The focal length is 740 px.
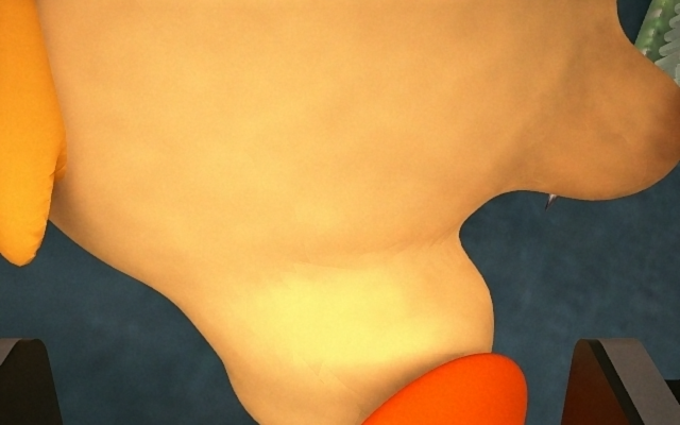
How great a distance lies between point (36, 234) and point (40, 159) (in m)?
0.011

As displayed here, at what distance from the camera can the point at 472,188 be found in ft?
0.355

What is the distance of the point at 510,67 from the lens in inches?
3.69

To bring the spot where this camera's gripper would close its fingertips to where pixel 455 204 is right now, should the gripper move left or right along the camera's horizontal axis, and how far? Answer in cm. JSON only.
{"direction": "right", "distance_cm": 2.1}

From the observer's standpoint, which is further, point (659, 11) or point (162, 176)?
point (659, 11)

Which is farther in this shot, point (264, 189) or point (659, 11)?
point (659, 11)

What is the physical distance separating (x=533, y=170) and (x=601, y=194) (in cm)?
1.3

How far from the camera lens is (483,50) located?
9.0cm

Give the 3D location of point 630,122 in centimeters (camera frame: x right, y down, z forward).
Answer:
(4.3, -1.3, 10.9)

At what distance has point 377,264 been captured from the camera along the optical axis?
11.1 centimetres

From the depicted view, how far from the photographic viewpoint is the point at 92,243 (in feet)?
0.380

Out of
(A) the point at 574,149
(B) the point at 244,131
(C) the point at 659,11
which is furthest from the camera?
(C) the point at 659,11

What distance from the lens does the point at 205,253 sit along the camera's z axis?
0.345 ft

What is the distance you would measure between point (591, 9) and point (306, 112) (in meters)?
0.044

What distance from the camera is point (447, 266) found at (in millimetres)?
122

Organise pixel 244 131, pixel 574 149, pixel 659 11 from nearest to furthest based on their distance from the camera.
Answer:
1. pixel 244 131
2. pixel 574 149
3. pixel 659 11

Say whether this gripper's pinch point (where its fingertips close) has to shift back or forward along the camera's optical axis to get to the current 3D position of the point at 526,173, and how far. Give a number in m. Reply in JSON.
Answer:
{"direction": "forward", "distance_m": 0.018}

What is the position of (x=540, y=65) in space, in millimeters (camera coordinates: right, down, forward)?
(26, -19, 97)

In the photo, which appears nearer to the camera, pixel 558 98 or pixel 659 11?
pixel 558 98

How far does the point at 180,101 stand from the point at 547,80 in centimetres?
4.9

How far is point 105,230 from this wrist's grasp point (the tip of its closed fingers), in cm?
3.8

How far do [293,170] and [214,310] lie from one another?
0.032 metres

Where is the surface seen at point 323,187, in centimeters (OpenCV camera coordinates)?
(-0.2, -0.3, 9.6)

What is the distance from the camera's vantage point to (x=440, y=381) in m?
0.097

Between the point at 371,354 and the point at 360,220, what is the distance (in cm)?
2.0

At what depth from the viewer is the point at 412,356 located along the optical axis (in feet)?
0.351

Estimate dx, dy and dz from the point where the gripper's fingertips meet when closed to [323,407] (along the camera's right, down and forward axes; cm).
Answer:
(0.1, 0.5, 1.1)
